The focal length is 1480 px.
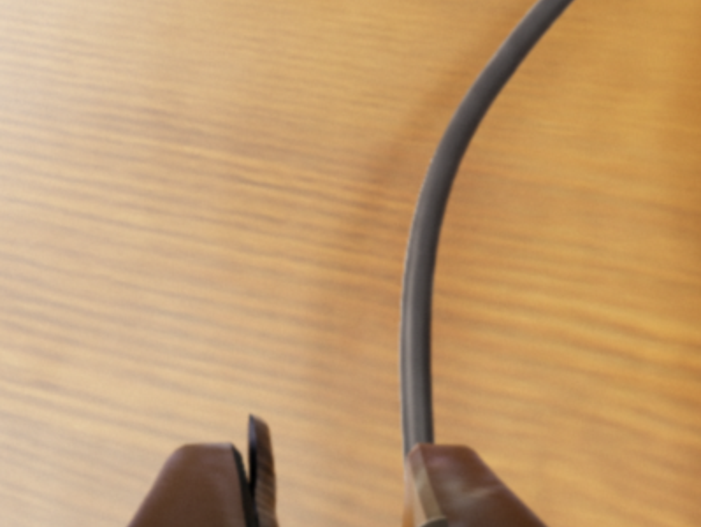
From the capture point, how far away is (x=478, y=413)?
0.713ft

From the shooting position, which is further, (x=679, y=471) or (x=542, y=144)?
(x=542, y=144)

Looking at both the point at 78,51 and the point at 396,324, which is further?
the point at 78,51

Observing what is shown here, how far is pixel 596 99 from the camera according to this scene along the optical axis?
0.227 metres

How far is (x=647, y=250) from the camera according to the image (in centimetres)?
21.7

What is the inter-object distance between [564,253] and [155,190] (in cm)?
7.1

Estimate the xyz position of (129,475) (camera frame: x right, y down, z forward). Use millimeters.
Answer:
(-35, 33, 233)

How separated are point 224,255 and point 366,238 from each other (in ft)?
0.080

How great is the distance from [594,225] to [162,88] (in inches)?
3.15

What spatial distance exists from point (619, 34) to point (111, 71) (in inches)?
3.48

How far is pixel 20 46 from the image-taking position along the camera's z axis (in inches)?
10.57

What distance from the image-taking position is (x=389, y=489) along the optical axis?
218 mm

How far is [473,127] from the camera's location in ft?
0.635

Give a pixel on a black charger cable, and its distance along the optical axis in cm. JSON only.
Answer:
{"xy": [420, 329], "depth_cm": 17.7}

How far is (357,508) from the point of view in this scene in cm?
21.9

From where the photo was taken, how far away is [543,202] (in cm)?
22.5

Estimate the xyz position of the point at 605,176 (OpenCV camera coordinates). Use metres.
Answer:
(0.038, -0.013, 0.223)
